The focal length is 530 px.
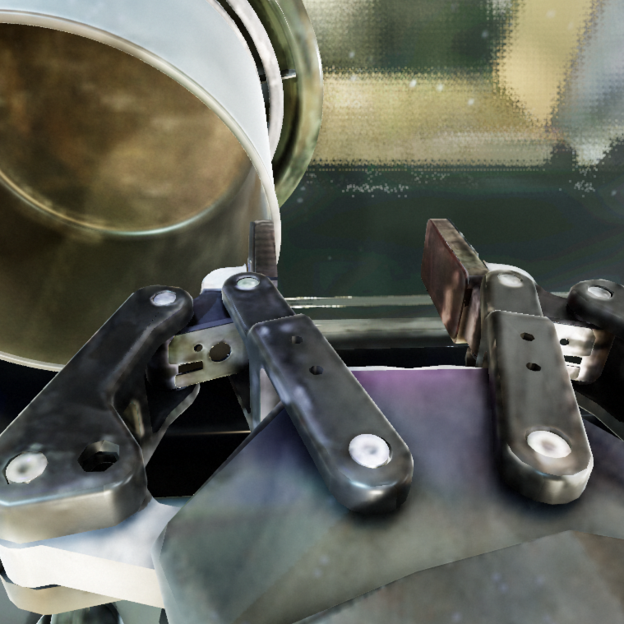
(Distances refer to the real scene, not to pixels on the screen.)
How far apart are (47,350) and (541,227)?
340mm

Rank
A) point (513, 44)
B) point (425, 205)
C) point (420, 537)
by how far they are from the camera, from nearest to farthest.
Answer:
point (420, 537) → point (513, 44) → point (425, 205)

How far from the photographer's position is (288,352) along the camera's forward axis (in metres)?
0.09

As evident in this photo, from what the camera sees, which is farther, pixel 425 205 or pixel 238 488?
pixel 425 205

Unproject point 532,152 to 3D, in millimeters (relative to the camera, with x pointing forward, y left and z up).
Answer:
(345, -144, 105)

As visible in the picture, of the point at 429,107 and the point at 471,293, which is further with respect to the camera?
the point at 429,107

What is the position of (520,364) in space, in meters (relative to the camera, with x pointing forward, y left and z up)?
(0.093, -0.036, -0.009)

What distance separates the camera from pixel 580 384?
5.16 inches

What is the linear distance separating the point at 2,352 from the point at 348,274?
241 millimetres

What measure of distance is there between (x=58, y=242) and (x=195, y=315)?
0.24 m

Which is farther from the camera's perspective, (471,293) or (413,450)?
(471,293)

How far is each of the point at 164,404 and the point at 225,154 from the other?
219mm

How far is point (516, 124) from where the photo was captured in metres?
0.33

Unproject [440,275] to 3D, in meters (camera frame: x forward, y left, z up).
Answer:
(0.154, -0.037, 0.011)

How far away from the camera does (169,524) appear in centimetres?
7.2

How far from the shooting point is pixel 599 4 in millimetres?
281

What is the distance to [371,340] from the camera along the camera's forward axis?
1.442ft

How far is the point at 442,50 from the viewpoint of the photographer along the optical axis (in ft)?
0.95

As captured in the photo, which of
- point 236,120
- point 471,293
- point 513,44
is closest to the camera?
point 471,293

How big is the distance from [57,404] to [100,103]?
0.786 feet

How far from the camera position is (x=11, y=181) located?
303 mm

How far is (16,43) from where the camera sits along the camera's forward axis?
248 mm

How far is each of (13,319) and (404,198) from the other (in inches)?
9.89
